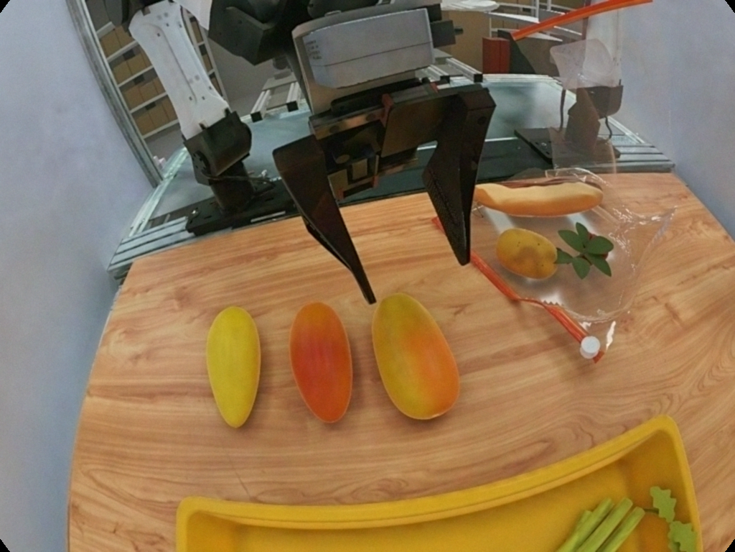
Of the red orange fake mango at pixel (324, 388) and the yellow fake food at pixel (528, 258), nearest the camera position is the red orange fake mango.
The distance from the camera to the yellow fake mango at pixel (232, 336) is 263 millimetres.
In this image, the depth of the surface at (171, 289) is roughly 388 millimetres.
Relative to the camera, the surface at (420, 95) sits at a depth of 139 millimetres.
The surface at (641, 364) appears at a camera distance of 225 millimetres.
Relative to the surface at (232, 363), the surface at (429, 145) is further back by 281 millimetres.
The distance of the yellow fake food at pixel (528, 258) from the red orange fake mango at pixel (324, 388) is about 229 millimetres.
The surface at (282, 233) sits 423 millimetres from the camera.
